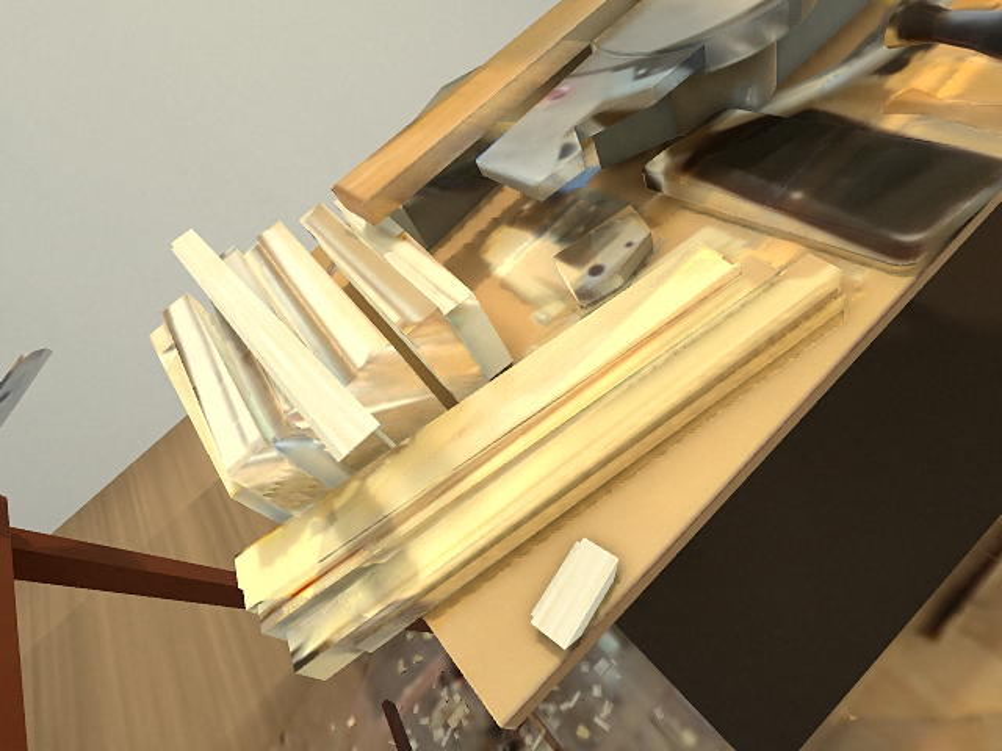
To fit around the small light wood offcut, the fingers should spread 2.5 centimeters.
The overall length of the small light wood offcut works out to 4.8 centimeters.
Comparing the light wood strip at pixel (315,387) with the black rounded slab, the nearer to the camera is the light wood strip.
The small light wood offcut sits 25.7 centimeters from the camera.
